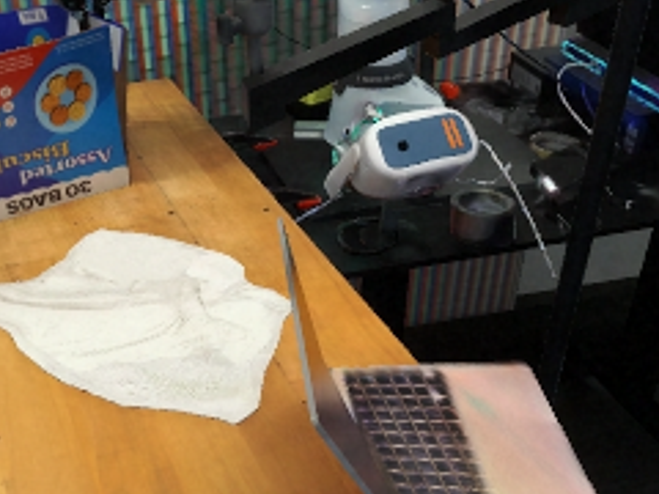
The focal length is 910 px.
Between the white towel at pixel (207, 347) and the spot at (451, 366), the distance is 10 inches.
In camera coordinates, the tape roll at pixel (487, 223) has a depth of 54 inches.
The segment joining the white vr headset at pixel (429, 157) and the spot at (53, 333) has a length of 21 inches.
The z-distance from the camera to the white vr headset at pixel (429, 157) is 49 inches.
